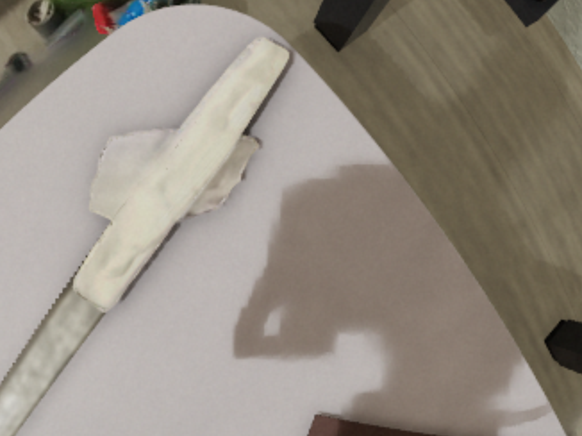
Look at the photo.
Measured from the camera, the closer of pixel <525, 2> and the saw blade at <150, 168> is the saw blade at <150, 168>.
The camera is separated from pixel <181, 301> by 18.3 centimetres.
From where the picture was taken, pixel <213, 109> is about 17.7 centimetres away.
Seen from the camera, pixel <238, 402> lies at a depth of 18.5 centimetres.
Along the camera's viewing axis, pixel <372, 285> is 19.5 centimetres out.
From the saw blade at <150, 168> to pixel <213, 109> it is 3.5 centimetres.
